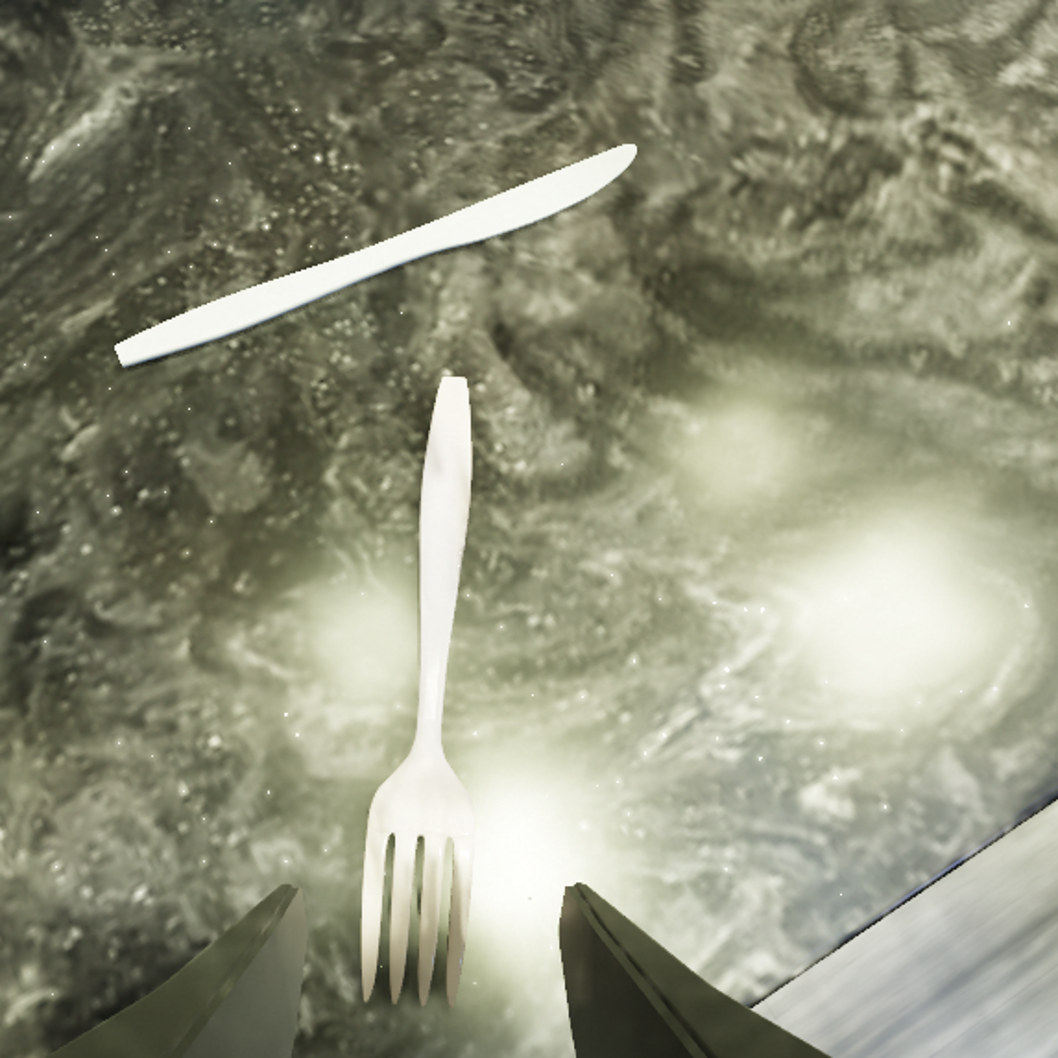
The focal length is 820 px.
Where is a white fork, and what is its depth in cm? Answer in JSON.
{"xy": [438, 796], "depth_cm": 20.4}
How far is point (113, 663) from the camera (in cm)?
22.7
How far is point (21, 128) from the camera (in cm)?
28.9
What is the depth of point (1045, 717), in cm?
22.5
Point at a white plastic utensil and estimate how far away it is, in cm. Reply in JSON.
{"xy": [586, 172], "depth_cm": 28.2}
